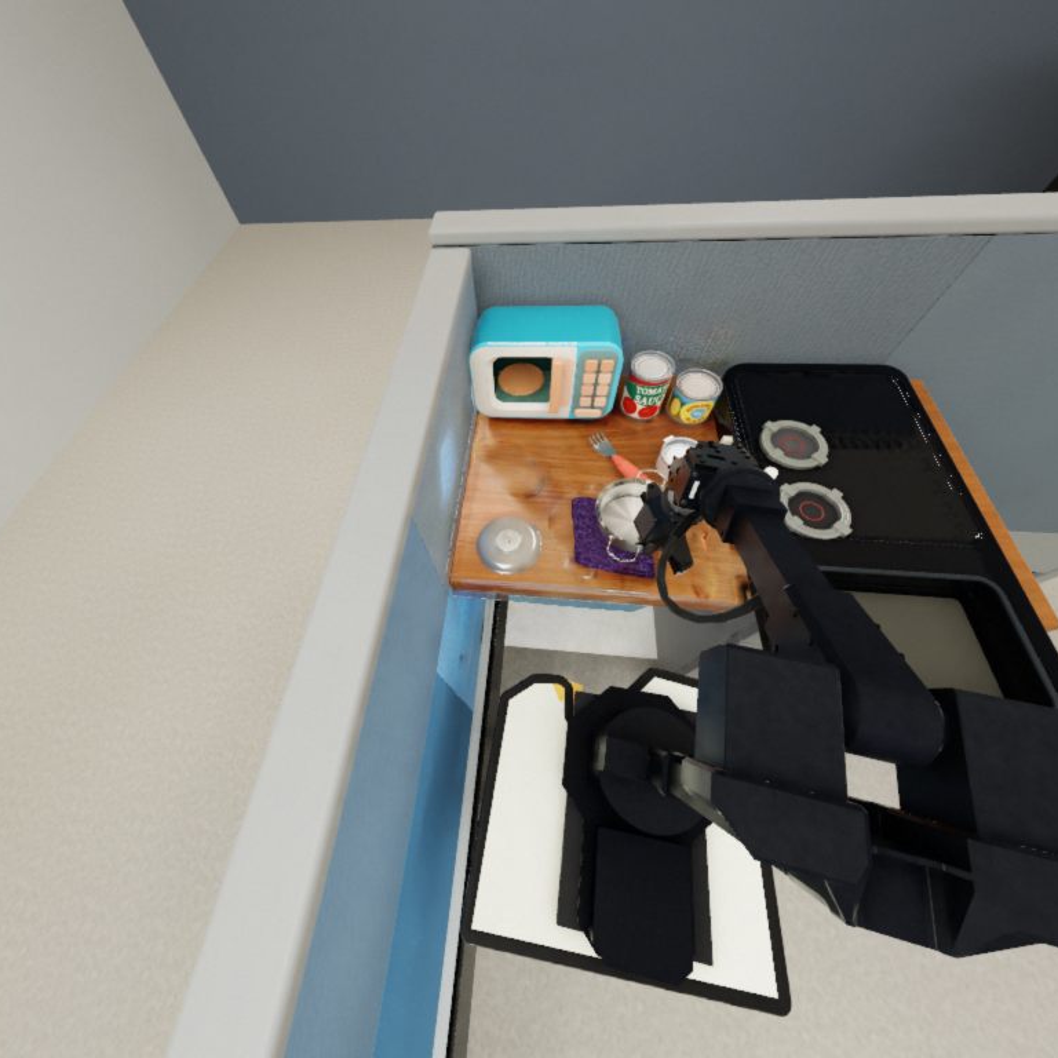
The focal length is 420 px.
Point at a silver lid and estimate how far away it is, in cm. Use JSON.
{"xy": [496, 547], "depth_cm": 58.4}
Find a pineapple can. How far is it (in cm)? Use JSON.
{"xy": [689, 397], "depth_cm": 63.5}
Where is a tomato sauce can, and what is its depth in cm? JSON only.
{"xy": [648, 382], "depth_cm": 62.5}
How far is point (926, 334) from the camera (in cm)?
63.1
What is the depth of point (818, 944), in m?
0.895
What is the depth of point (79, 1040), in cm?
90.3
